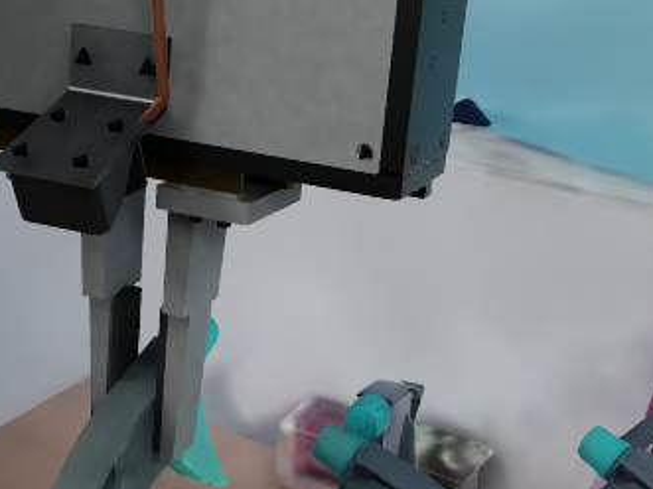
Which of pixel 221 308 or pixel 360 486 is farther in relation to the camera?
pixel 221 308

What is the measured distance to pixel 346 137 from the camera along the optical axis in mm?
272

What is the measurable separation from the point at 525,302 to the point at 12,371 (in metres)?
0.421

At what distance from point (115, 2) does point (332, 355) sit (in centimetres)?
45.9

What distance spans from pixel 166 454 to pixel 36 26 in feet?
0.409

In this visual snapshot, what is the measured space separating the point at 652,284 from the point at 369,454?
0.280 meters

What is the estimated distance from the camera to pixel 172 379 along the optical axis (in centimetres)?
32.3

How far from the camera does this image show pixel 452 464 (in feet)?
2.157

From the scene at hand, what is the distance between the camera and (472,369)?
67.5 cm

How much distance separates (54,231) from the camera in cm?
80.8

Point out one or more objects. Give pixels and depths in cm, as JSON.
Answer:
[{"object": "green bottle", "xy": [383, 482], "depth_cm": 37.9}]

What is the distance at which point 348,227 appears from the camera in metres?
0.689

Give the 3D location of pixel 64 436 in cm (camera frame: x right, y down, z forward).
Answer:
(-17.3, 12.8, 76.5)

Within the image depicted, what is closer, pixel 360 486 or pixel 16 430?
pixel 360 486

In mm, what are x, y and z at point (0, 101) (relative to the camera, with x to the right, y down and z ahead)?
(-85, -38, 304)

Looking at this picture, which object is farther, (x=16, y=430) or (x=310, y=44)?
(x=16, y=430)

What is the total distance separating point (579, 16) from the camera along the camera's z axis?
2.198ft

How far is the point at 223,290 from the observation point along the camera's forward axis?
750mm
